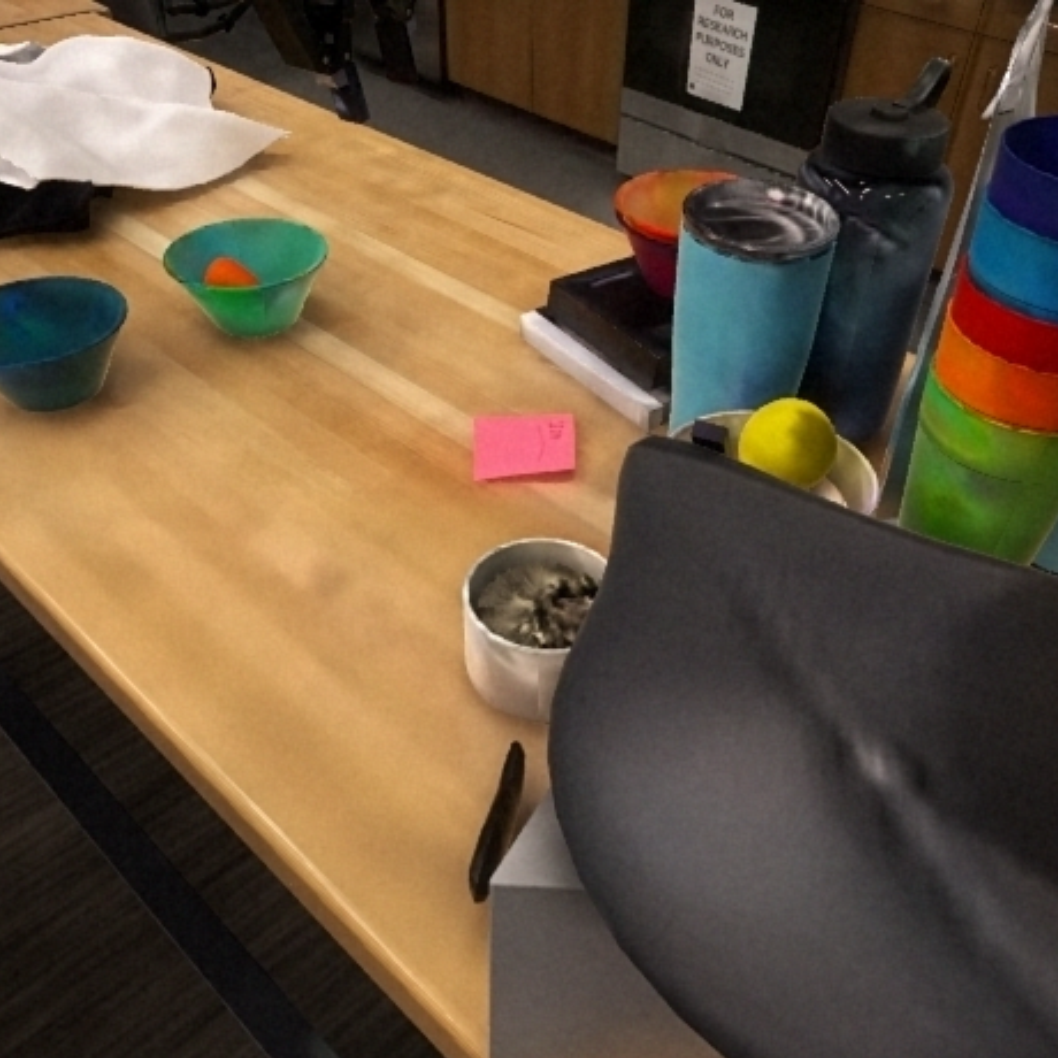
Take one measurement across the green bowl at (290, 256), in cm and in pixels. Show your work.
Real size ≈ 10.0 cm
Edges: (173, 278), (315, 278)
Size in pixels = 315 − 173 = 142 px
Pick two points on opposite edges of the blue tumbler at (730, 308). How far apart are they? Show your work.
Real size ≈ 8.0 cm
Edges: (674, 304), (818, 315)
Size in pixels = √((818 − 674)² + (315 − 304)²) = 144 px
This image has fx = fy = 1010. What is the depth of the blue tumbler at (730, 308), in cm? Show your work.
Depth = focal length × real size / size in pixels = 1010 × 8.0 / 144 = 56.1 cm
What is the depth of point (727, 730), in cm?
29.4
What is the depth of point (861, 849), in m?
0.259
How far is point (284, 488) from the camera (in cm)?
64.4
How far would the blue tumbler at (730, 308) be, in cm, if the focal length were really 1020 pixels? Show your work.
Depth = focal length × real size / size in pixels = 1020 × 8.0 / 144 = 56.7 cm
